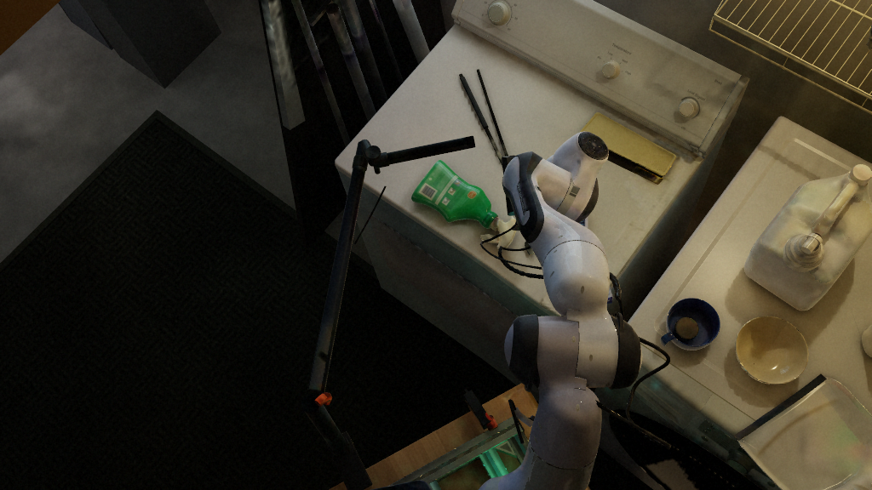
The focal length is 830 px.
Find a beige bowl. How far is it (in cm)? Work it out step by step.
Pixel: (775, 346)
Endpoints: (771, 316), (771, 384)
Apparent size = 384 - 316 = 68 px
True size ≈ 13.8 cm
Depth = focal length * true size / apparent size = 830 * 13.8 / 68 = 168.4 cm
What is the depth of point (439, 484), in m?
1.868
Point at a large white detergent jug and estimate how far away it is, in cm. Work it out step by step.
Pixel: (819, 199)
Endpoints: (771, 292), (856, 182)
Apparent size = sqrt((856 - 771)^2 + (292 - 182)^2) = 139 px
True size ≈ 28.9 cm
Depth = focal length * true size / apparent size = 830 * 28.9 / 139 = 172.6 cm
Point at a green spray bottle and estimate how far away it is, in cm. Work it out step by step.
Pixel: (472, 206)
Endpoints: (423, 177), (490, 225)
Apparent size = sqrt((490 - 423)^2 + (225 - 177)^2) = 82 px
True size ≈ 20.1 cm
Depth = focal length * true size / apparent size = 830 * 20.1 / 82 = 203.5 cm
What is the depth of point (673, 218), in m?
2.176
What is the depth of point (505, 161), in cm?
175.0
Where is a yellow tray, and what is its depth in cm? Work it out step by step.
Pixel: (634, 146)
Endpoints: (587, 122), (670, 167)
Apparent size = sqrt((670 - 587)^2 + (167 - 122)^2) = 94 px
True size ≈ 23.4 cm
Depth = focal length * true size / apparent size = 830 * 23.4 / 94 = 206.6 cm
